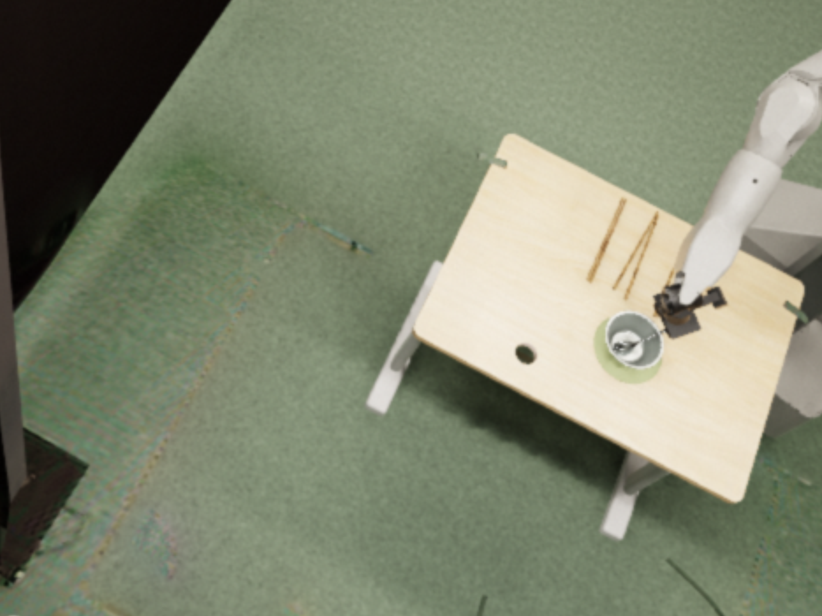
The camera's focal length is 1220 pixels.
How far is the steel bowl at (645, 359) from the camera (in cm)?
259.0
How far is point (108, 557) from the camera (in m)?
2.964
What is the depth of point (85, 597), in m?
2.913
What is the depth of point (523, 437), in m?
3.297
